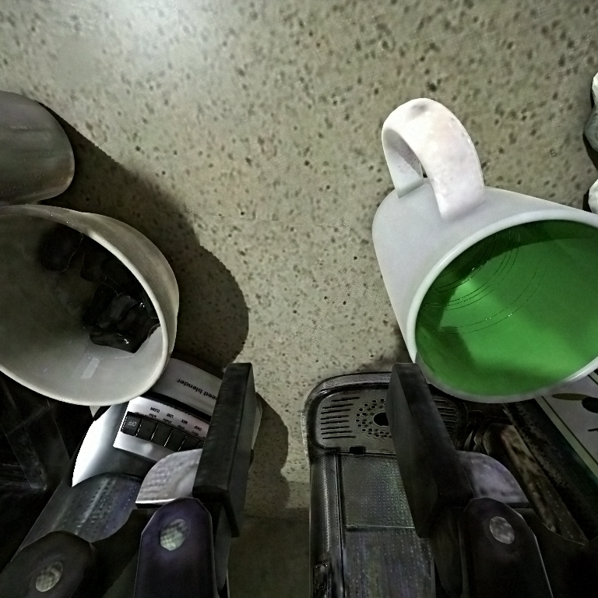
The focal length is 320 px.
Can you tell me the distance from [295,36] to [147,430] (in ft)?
1.04

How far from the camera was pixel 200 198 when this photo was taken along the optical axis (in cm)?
25.7

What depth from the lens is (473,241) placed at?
0.356 feet

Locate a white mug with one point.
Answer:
(501,303)

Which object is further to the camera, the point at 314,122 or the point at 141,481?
the point at 141,481

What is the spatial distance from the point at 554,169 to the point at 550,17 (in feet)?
0.30

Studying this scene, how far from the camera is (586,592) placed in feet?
0.17

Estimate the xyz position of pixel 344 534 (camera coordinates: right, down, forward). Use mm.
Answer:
(41, 212, 286)

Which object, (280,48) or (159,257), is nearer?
(280,48)

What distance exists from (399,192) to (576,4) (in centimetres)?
14.8

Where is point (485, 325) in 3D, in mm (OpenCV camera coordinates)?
(106, 15, 181)

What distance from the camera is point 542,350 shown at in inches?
5.88

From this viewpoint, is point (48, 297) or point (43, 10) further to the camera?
point (48, 297)

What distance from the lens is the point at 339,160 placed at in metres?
0.24

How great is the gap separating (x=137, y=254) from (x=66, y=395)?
0.15m

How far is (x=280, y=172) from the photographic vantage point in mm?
244

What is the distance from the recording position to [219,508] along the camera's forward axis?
0.06 m

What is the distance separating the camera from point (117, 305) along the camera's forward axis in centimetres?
27.7
